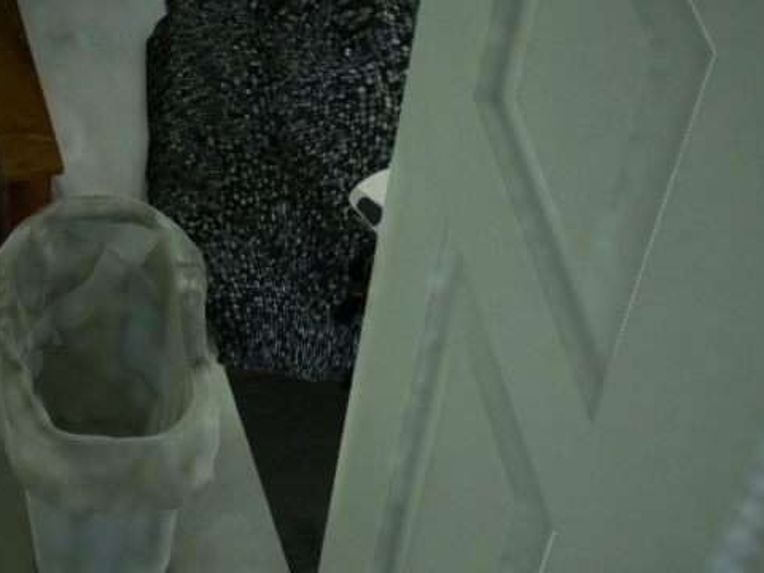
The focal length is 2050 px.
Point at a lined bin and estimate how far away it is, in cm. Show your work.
Location: (121, 486)
Opposite edges: (0, 396), (211, 375)
Size in the image = √((211 - 0)² + (396 - 375)²) = 212 px
Real size ≈ 18.1 cm
Depth = focal length · real size / size in the image = 2050 · 18.1 / 212 = 175.0 cm
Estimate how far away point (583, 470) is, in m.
1.049
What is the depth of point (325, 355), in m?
2.315
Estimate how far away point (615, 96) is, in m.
0.950
